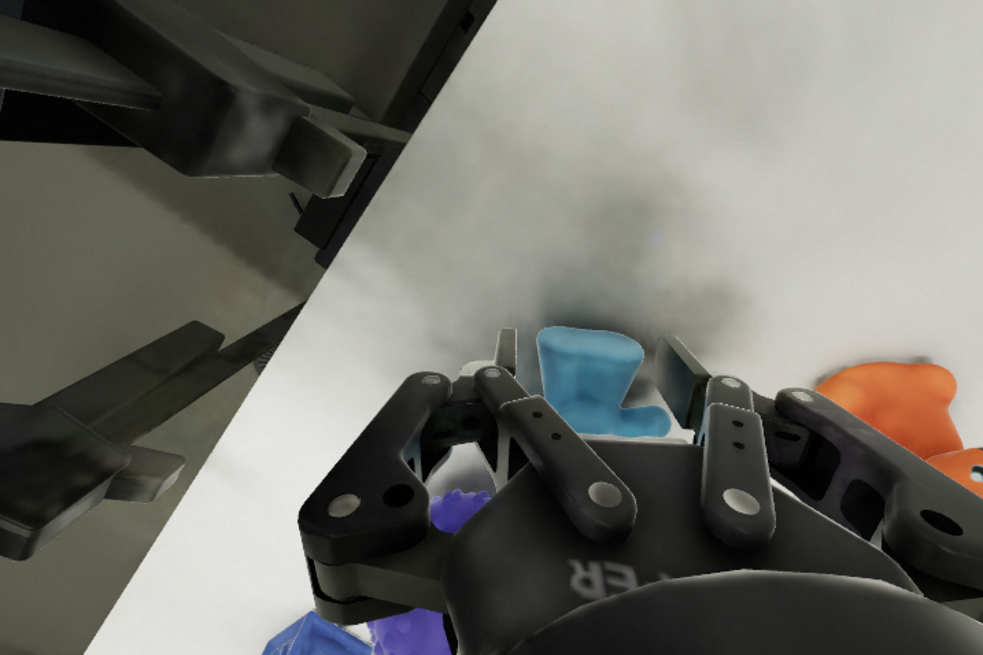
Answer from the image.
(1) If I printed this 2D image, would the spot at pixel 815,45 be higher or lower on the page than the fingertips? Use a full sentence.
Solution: The spot at pixel 815,45 is higher in the 2D image.
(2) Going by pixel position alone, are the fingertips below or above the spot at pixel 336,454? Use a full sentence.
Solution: The fingertips appear above the spot at pixel 336,454 in the 2D image.
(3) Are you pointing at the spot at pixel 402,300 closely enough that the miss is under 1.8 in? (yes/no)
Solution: No.
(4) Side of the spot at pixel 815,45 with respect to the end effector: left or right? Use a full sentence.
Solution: Relative to the end effector, the spot at pixel 815,45 falls on the right.
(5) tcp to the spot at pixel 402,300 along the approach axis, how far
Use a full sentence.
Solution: The forward distance from the fingertips along the tool axis to the spot at pixel 402,300 is 1.3 cm.
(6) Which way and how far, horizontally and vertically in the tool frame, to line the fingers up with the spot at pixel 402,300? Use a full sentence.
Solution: Aligning the claw with the spot at pixel 402,300 in the gripper's own frame takes 8.1 cm to the left and 1.6 cm up.
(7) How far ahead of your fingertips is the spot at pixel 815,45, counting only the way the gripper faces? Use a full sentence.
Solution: The remaining forward travel before the fingers are even with the spot at pixel 815,45 is 1.0 cm.
